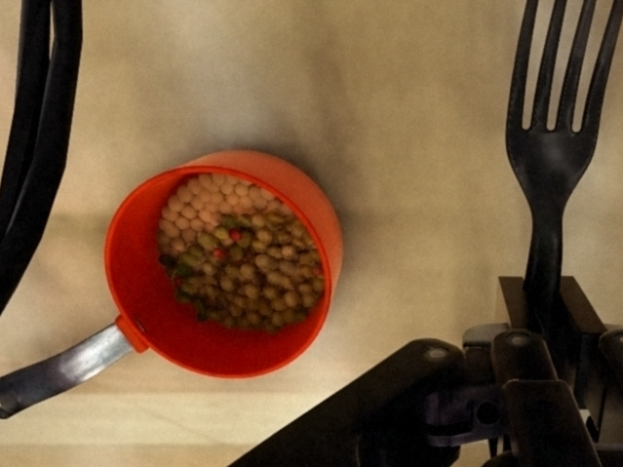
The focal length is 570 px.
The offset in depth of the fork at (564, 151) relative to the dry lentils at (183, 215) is -73mm.
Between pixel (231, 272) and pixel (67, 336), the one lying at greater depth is pixel (67, 336).
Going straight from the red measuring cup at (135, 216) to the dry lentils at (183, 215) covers 18mm.
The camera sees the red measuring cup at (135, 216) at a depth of 199mm.
